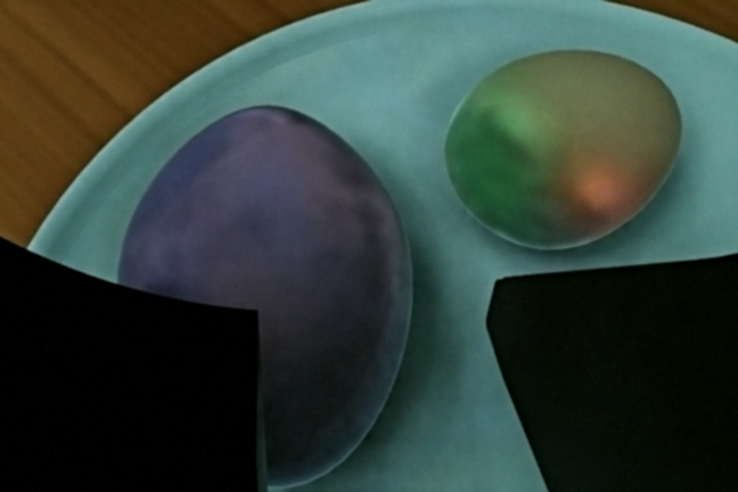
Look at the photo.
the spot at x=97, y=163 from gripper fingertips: 0.082m
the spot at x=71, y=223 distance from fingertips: 0.080m
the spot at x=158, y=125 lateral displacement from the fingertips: left by 0.040m
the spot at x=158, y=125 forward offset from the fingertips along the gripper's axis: 0.072m
